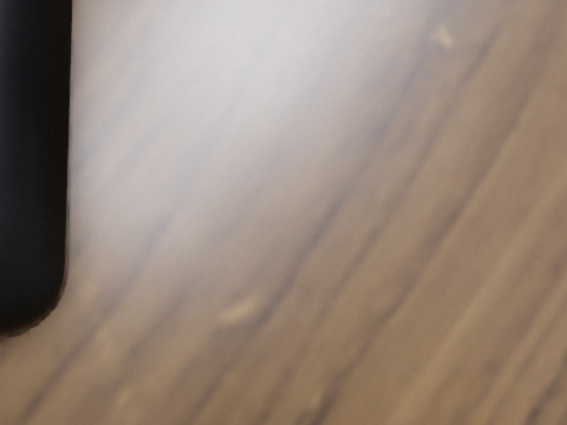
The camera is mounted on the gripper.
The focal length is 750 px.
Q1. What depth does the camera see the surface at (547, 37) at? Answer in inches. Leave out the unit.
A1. 4.7

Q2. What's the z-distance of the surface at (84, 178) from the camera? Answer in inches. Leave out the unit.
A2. 4.4

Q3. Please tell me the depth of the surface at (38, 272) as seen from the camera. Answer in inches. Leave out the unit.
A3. 4.1

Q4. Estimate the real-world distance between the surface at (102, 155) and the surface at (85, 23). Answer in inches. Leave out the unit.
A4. 0.8

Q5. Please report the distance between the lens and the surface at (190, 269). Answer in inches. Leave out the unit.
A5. 4.5

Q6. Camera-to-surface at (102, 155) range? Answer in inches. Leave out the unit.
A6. 4.4

